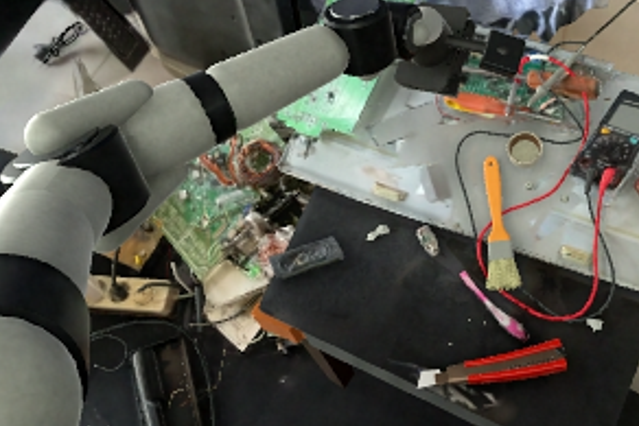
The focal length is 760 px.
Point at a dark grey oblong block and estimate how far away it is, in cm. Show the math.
Pixel: (307, 256)
Opposite edges: (273, 268), (339, 246)
Apparent span = √((339 − 273)² + (268 − 246)²) = 70 px
Physical span ≈ 8.7 cm
Depth = focal length × physical span / apparent span = 760 × 8.7 / 70 = 94.5 cm
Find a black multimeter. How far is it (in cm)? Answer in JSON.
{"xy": [591, 171], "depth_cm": 92.7}
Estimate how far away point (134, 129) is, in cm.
59.9
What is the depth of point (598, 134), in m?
0.965
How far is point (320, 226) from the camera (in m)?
1.021
